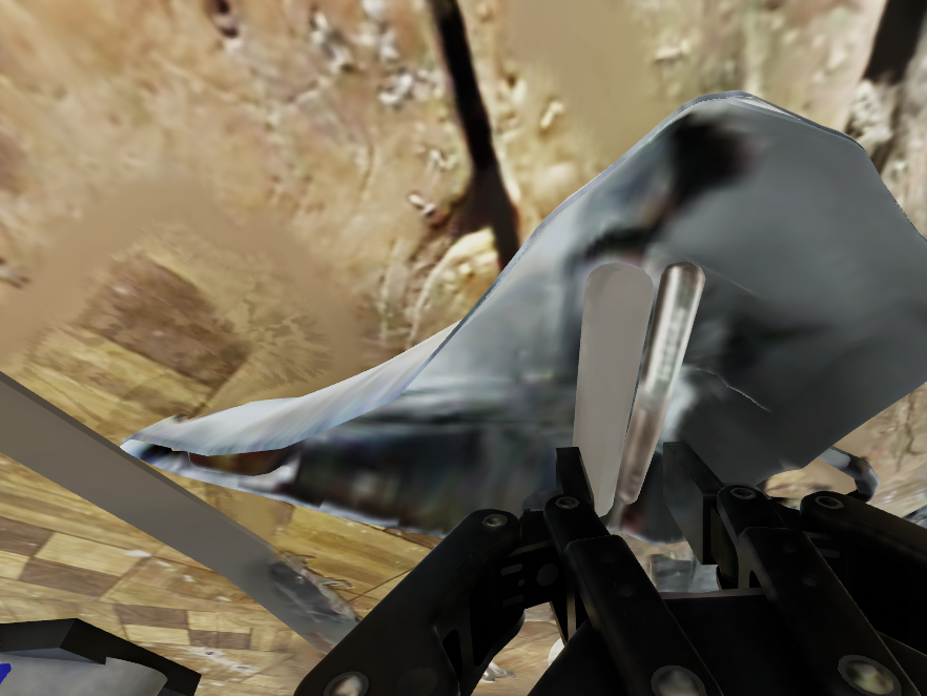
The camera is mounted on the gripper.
If the hand keeps moving straight where it points, how far until the fingertips are level with the long dark flat strip seen at <35, 417> in inches? Answer: 1.0 inches
What side-to-side motion aligns the claw with the long dark flat strip seen at <35, 417> in inches? Answer: left by 8.9 inches
How much farther forward along the gripper's axis is the black curved strip seen at <865, 471> than the fingertips in inches? Answer: 2.7 inches
How far is the spot at pixel <437, 503> from my fingertips in inches? Answer: 3.3 inches
Looking at the image, how far left or right of the fingertips is the black curved strip seen at <865, 471> in inches? Answer: right by 5.5 inches
Side offset from my fingertips to the spot at pixel <173, 530> in inches? Answer: left by 8.7 inches
How far away from the viewer does the spot at pixel <173, 530> sit in inches? Answer: 9.9 inches
